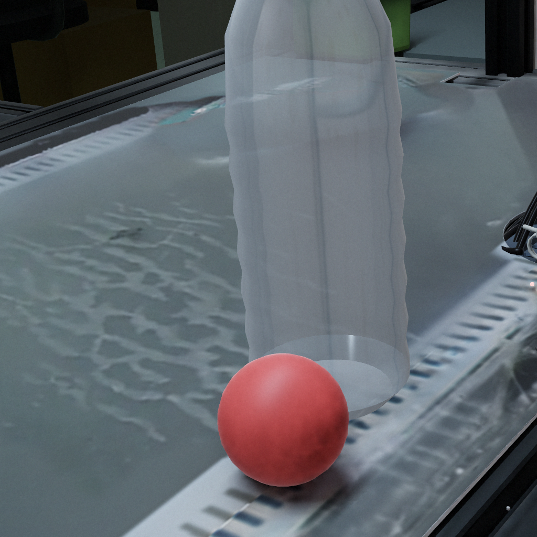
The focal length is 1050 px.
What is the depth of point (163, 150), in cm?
72.2
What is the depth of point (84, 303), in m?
0.501
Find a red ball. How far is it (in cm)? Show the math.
Position in the image: (279, 394)
Opposite edges: (280, 486), (285, 353)
Size in the image = sqrt((285 - 280)**2 + (486 - 353)**2) = 133 px
Real size ~ 4.3 cm
Depth = focal length * real size / size in the image = 1050 * 4.3 / 133 = 33.9 cm
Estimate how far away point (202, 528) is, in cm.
33.5
